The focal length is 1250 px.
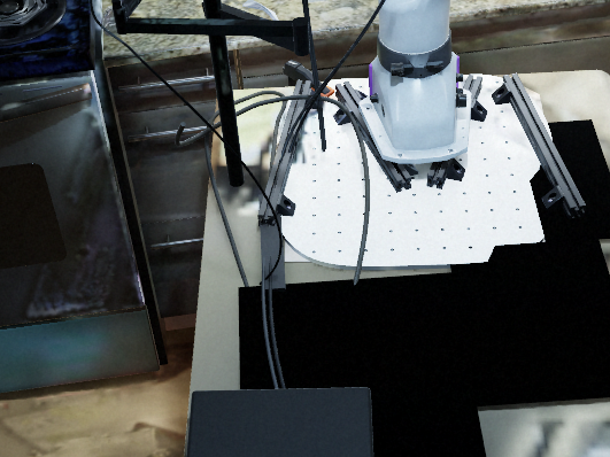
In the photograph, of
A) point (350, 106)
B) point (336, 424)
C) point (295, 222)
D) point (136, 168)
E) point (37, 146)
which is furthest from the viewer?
point (136, 168)

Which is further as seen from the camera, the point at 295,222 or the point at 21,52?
the point at 21,52

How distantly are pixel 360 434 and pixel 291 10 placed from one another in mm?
972

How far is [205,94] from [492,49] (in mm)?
550

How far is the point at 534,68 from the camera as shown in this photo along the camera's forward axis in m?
2.420

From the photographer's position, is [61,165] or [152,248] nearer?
[61,165]

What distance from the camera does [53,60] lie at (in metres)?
2.167

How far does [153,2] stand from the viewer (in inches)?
93.10

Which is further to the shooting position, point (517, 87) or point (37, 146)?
point (37, 146)

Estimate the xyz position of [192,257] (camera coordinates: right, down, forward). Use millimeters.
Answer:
(-239, 62, 2662)

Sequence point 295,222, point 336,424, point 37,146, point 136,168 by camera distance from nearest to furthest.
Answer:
point 336,424
point 295,222
point 37,146
point 136,168

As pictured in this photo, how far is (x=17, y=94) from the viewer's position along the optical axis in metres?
2.210

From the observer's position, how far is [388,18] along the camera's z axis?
1.936m

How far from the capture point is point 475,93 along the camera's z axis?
2.137 meters

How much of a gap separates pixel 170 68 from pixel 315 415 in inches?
35.61

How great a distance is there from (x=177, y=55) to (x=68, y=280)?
0.561 m

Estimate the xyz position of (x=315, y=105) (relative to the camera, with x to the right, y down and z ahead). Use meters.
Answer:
(0.018, -0.212, 2.156)

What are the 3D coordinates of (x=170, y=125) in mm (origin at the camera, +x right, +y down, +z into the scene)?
(-258, -197, 2406)

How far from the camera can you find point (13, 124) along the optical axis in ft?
7.392

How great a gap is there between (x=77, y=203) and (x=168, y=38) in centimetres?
37.4

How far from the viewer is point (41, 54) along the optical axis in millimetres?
2167

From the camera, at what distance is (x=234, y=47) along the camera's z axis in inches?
89.32

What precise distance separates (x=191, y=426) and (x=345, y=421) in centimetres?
20.1
